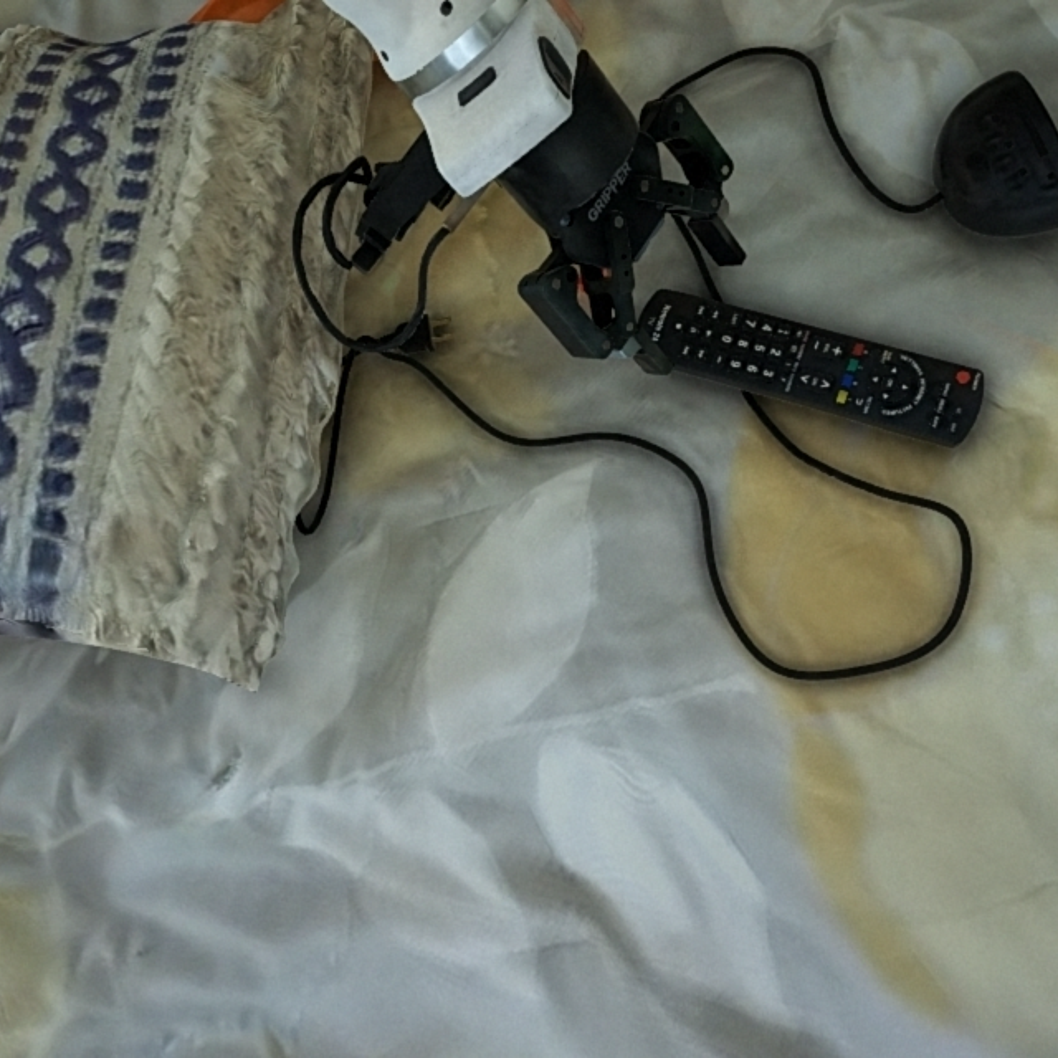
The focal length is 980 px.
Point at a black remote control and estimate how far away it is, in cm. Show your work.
Pixel: (862, 392)
Edges: (798, 404), (818, 327)
Size in pixels = √((818 − 798)² + (404 − 327)²) = 80 px
Actual size ≈ 5.2 cm
Depth = focal length × actual size ÷ size in pixels = 980 × 5.2 ÷ 80 = 63.7 cm
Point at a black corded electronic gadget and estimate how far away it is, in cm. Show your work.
Pixel: (999, 171)
Edges: (965, 97), (1033, 234)
Size in pixels = √((1033 − 965)² + (234 − 97)²) = 153 px
Actual size ≈ 9.6 cm
Depth = focal length × actual size ÷ size in pixels = 980 × 9.6 ÷ 153 = 61.5 cm
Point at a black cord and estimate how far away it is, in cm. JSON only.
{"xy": [417, 341], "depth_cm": 67.8}
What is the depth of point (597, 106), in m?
0.478
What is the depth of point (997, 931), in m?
0.524
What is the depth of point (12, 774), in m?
0.657
